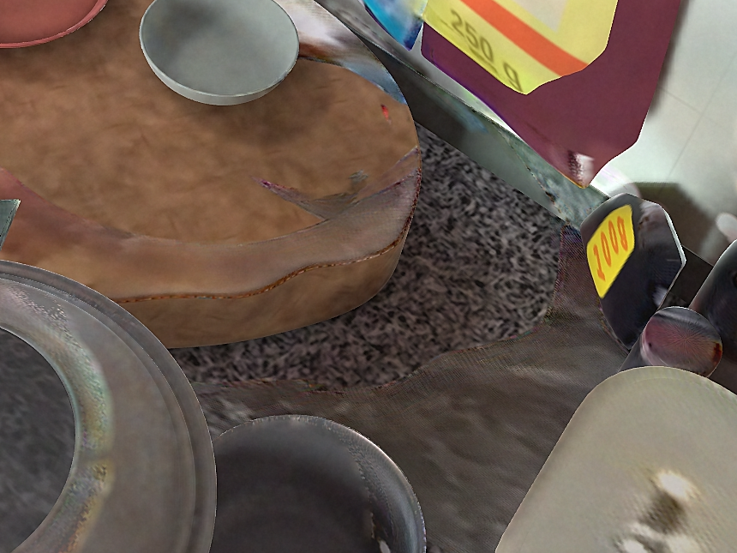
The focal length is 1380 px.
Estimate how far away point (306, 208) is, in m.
1.10
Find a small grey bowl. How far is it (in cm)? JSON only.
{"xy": [222, 23], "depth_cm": 119.9}
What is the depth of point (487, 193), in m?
1.25
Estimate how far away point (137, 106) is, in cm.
112.8
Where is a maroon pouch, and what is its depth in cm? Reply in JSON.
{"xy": [579, 144], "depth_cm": 108.5}
